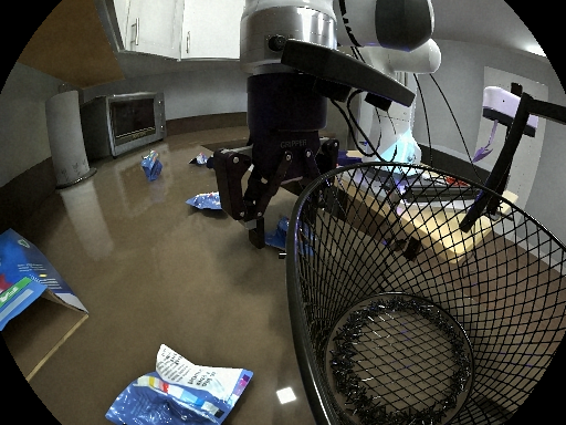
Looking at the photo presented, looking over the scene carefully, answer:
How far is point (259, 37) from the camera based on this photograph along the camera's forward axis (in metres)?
0.119

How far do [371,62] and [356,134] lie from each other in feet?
2.338

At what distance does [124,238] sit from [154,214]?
0.226 feet

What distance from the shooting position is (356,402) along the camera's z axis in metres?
0.086

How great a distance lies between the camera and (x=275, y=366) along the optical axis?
11.3cm

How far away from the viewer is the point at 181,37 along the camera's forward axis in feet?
2.387

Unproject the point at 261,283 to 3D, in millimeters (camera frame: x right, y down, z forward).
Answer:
(-19, 64, 181)

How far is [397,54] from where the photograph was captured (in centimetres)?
36.4

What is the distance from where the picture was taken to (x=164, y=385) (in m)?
0.069

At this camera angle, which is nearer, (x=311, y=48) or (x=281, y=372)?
(x=311, y=48)

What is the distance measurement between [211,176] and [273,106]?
321mm

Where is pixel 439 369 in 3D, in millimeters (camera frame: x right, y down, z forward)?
(114, 114, 93)

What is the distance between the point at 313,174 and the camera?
8.35 inches

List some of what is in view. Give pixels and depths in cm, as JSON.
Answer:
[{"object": "white paper towel roll", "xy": [67, 132], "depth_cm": 37.1}, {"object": "paper towel holder", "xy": [90, 173], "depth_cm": 48.2}, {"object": "black mesh basket", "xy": [307, 354], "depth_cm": 3.0}, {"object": "toaster oven", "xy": [144, 111], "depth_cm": 78.3}, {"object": "wrapper", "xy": [150, 163], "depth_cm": 40.1}]

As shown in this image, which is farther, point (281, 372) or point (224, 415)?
point (281, 372)

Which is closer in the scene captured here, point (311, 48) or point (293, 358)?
point (311, 48)

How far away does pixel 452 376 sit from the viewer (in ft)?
0.275

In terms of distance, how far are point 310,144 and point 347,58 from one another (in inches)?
5.02
